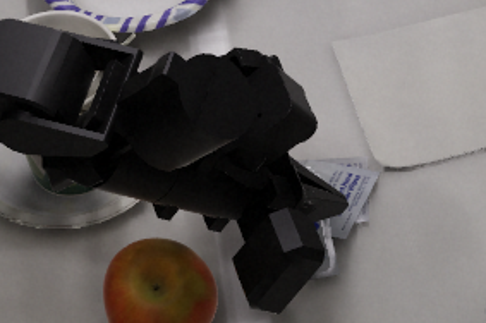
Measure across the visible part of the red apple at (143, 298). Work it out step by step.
Physical size: about 7.5 cm
Edge pixels: (103, 298), (217, 298)
Apparent size = 217 - 103 = 114 px
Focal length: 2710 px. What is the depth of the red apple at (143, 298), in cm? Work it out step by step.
Depth = focal length * physical size / apparent size = 2710 * 7.5 / 114 = 178.3 cm
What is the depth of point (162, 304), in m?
1.762
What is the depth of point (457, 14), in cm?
196.8
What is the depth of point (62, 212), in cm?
187.9
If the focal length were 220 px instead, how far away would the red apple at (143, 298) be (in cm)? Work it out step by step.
Depth = focal length * physical size / apparent size = 220 * 7.5 / 114 = 14.5 cm
